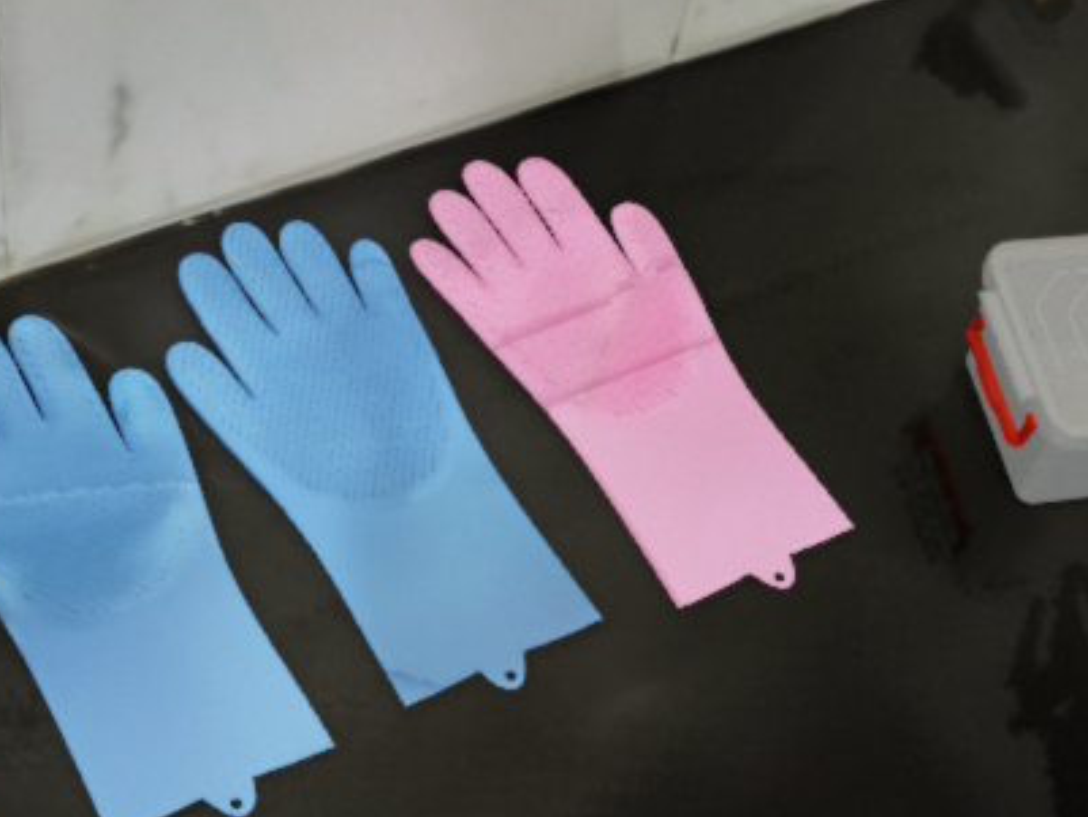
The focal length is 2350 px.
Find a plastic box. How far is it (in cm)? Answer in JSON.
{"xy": [1026, 470], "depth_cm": 142.0}
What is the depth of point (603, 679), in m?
1.318
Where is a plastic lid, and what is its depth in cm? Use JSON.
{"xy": [1073, 335], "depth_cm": 139.1}
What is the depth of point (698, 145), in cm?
151.8
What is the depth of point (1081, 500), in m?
1.455
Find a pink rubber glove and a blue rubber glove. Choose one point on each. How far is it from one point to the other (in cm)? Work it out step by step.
Pink rubber glove: pixel (698, 443), depth ≈ 140.4 cm
Blue rubber glove: pixel (142, 674), depth ≈ 125.1 cm
Difference in the image plane ≈ 32.6 cm
Depth difference = 140.4 - 125.1 = 15.3 cm
Total distance = sqrt(difference in the image plane^2 + depth difference^2) = sqrt(32.6^2 + 15.3^2) = 36.0 cm
